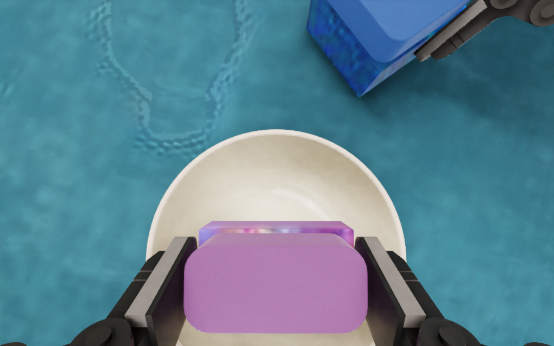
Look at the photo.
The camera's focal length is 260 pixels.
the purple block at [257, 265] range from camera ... 8.4 centimetres
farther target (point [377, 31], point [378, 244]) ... point [377, 31]
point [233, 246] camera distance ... 8.4 centimetres
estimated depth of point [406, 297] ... 7.0 centimetres
